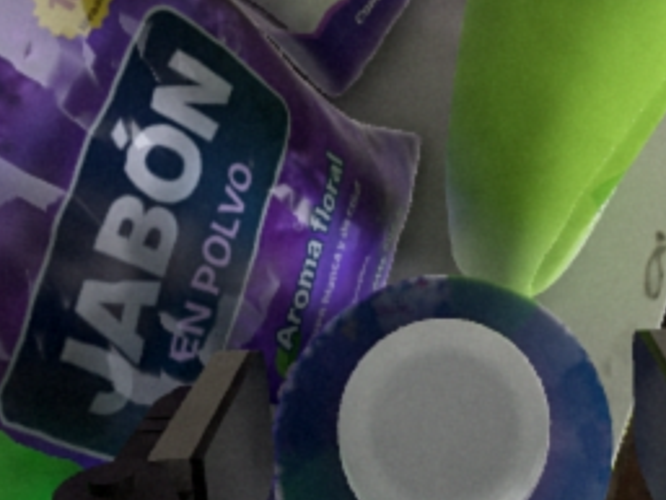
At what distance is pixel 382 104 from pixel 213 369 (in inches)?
12.31

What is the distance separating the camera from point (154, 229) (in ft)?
1.022

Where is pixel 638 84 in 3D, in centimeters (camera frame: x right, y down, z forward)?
(6.7, -3.6, 21.3)

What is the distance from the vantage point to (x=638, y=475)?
4.194 feet

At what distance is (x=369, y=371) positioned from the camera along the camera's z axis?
142 millimetres

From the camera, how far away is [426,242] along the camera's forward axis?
0.430m

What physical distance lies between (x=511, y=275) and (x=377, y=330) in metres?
0.155

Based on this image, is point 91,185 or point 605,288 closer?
point 91,185

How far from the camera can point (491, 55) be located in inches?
8.67

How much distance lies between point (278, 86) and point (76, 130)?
7.1 centimetres

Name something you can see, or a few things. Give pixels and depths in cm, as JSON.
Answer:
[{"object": "green softener bottle", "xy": [540, 141], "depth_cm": 22.9}]

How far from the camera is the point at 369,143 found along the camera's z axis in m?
0.384

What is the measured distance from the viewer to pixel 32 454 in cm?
19.2

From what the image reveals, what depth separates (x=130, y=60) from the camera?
0.996 ft

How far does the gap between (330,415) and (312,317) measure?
0.174 m

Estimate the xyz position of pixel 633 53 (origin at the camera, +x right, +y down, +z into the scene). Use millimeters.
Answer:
(63, -41, 204)
